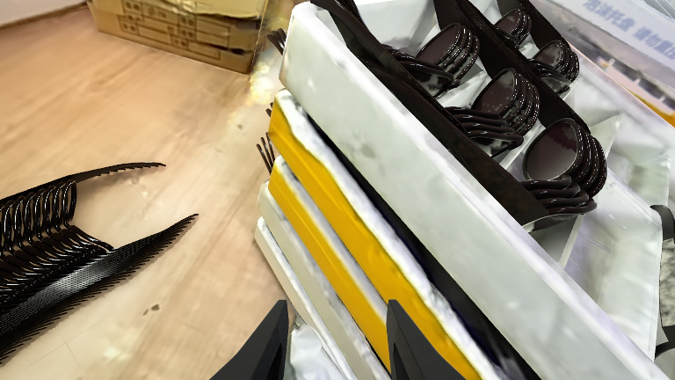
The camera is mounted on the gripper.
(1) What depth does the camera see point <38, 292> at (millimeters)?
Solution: Estimated at 359 mm.
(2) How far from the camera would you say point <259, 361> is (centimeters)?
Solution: The depth is 7.9 cm.
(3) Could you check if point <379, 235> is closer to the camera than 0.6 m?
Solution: yes
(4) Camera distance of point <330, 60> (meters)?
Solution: I'd estimate 0.179 m.
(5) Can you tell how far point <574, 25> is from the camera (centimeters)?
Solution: Its depth is about 45.0 cm.
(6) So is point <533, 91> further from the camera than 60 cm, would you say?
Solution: no
